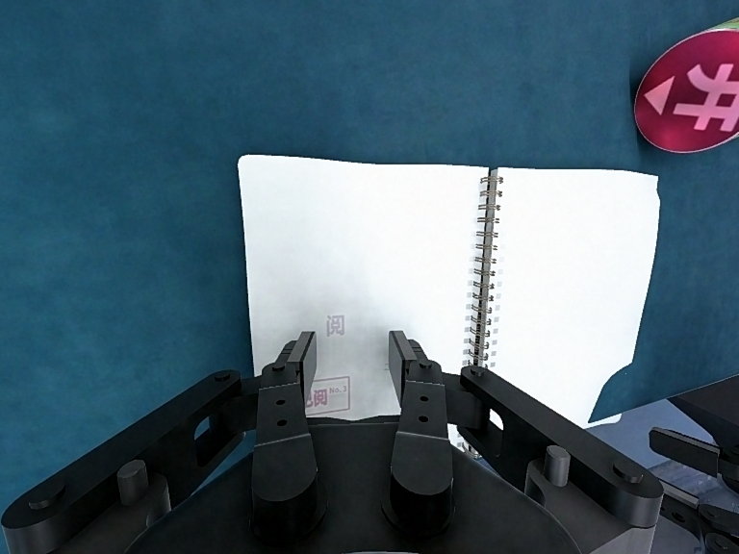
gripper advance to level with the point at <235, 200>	0.031 m.
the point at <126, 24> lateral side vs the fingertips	Left.
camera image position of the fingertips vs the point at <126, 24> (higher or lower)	Lower.
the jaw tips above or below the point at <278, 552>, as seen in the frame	Above.
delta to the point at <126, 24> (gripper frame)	Left by 0.107 m, then up by 0.160 m, then forward by 0.025 m.
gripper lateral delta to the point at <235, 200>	Left by 0.065 m.
